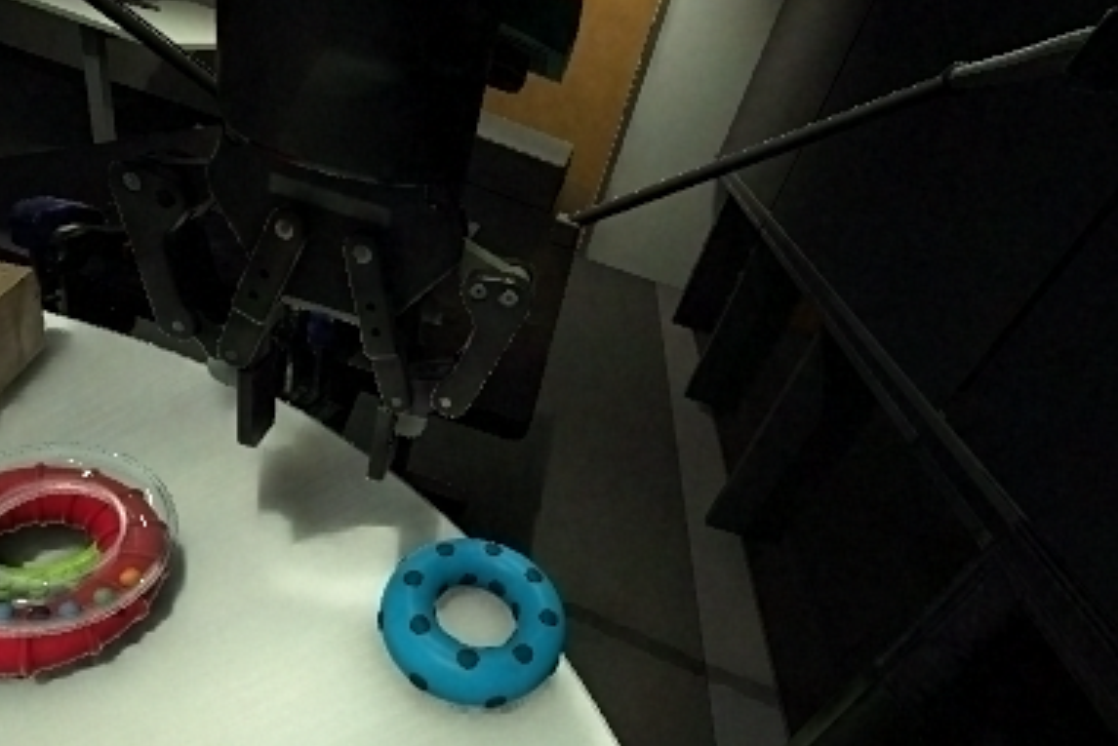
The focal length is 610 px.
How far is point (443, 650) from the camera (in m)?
0.278
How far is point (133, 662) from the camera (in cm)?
25.9
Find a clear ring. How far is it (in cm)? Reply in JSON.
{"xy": [4, 598], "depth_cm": 21.5}
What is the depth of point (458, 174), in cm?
18.9
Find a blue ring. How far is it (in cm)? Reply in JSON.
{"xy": [525, 665], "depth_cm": 28.7}
